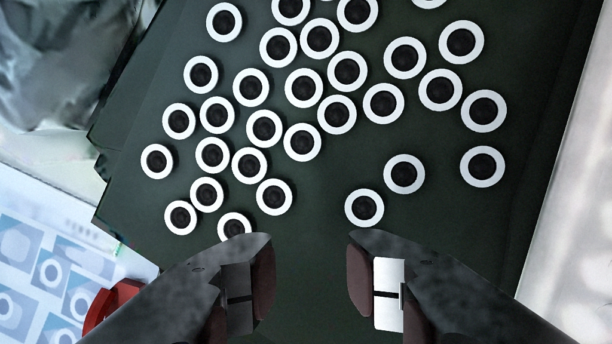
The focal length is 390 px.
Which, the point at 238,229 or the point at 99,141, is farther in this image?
the point at 99,141

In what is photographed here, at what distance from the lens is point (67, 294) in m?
0.408

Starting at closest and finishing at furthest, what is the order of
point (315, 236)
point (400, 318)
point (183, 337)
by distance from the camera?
point (183, 337) < point (400, 318) < point (315, 236)

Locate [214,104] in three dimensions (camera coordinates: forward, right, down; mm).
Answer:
(282, -66, -49)

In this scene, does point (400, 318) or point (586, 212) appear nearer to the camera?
point (400, 318)

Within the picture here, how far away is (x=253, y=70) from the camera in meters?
0.272

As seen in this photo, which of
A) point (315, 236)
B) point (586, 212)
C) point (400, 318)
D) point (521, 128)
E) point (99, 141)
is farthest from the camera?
point (99, 141)

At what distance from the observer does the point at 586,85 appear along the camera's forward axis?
0.729ft

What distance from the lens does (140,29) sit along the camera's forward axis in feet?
1.069

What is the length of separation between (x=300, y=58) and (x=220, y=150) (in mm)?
88

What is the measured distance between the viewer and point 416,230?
0.268m

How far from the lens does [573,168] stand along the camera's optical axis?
219mm

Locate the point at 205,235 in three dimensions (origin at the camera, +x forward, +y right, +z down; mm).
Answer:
(300, -77, 49)

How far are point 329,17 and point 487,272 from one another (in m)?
0.203

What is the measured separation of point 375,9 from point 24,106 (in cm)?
29.7

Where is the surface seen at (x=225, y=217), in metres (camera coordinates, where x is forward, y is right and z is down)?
(0.288, -0.060, 0.033)

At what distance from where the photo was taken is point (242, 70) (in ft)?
0.922

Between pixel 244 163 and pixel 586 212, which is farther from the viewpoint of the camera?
pixel 244 163

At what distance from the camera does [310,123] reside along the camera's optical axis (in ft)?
0.902

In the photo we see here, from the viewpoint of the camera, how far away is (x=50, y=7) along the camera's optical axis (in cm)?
27.6

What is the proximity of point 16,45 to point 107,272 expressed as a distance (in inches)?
8.81

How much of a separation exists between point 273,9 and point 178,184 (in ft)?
0.481

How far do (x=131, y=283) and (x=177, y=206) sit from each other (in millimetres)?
137
